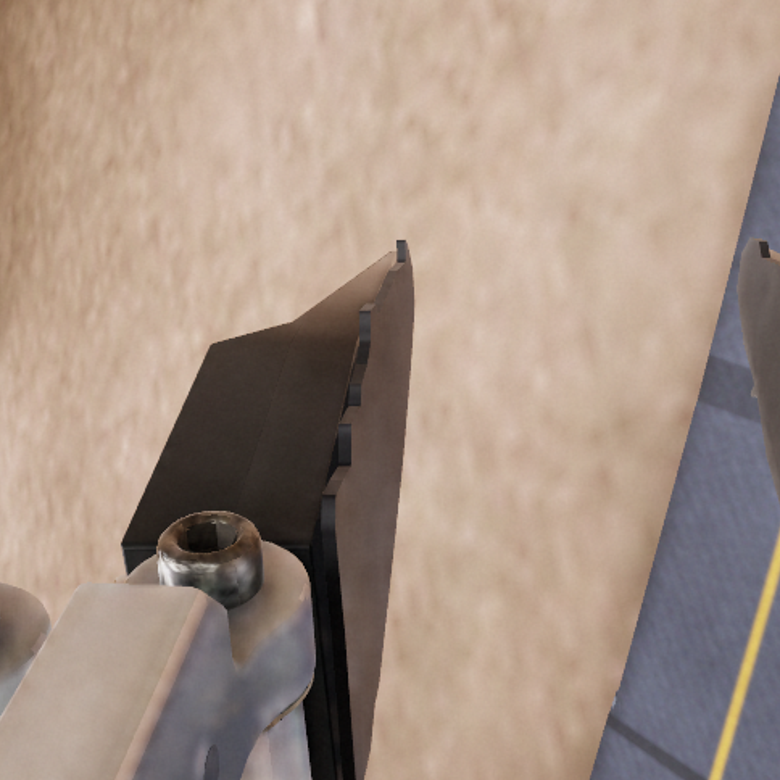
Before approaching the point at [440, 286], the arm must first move 0.02 m left and 0.09 m down.
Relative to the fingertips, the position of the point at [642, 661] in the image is lower.
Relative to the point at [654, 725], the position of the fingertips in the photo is higher.
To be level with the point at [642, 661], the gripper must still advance 0.10 m.
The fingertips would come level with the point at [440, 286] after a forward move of 0.20 m.
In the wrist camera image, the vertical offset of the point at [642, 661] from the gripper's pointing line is 0.13 m down.
